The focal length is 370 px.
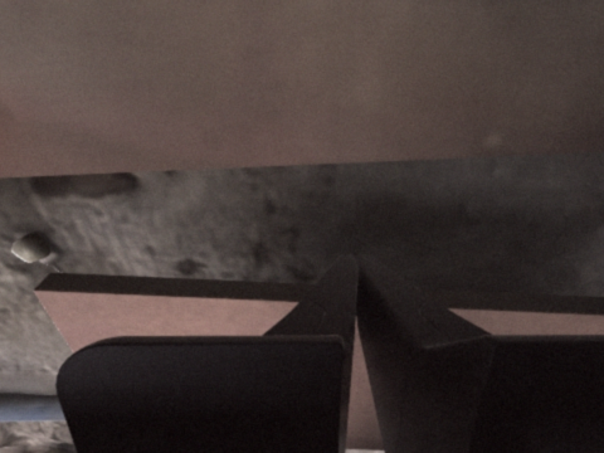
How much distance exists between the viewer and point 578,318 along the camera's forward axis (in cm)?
10.5

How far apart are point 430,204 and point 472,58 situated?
6.8cm

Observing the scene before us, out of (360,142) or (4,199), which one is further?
(4,199)

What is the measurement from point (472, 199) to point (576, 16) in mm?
74

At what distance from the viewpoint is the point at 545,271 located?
0.160 m

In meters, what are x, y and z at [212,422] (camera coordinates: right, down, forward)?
(-0.009, 0.021, 0.041)

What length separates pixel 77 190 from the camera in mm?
162

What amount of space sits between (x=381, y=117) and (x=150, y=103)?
6.2 centimetres

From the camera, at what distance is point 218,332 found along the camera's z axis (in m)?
0.125

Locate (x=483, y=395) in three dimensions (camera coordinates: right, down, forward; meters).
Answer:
(0.020, 0.018, 0.038)

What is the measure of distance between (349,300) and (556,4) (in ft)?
0.271

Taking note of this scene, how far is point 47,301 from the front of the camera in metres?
0.123

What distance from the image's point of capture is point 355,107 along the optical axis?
97 mm

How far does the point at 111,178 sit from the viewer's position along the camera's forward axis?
0.159m

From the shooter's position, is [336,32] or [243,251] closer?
[336,32]

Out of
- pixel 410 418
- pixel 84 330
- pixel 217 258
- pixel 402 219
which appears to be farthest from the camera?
pixel 217 258

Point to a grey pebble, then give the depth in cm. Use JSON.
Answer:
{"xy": [25, 247], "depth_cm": 17.3}

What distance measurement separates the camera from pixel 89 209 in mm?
167
